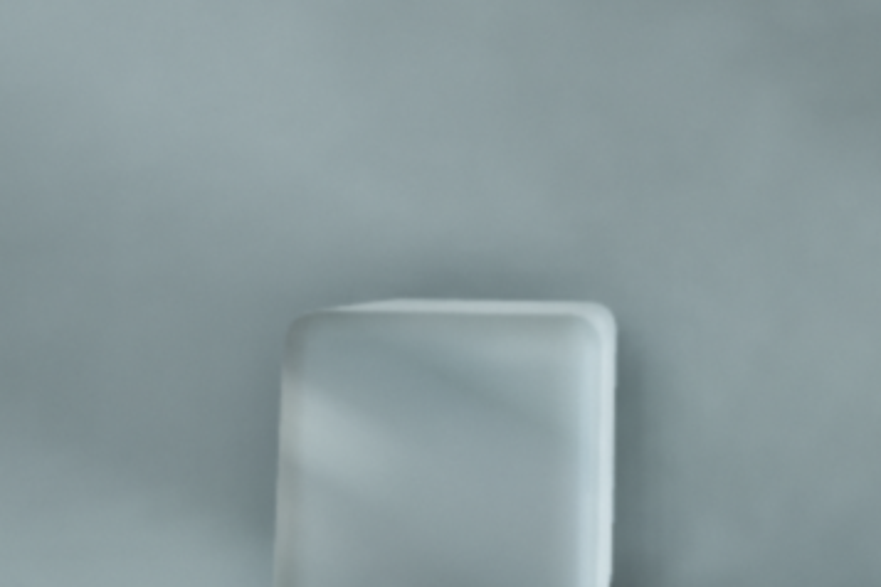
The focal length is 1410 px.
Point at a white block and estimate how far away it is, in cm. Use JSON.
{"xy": [512, 519], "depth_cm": 12.4}
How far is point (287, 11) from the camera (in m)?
0.176
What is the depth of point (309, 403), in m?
0.125
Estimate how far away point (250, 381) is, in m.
0.172
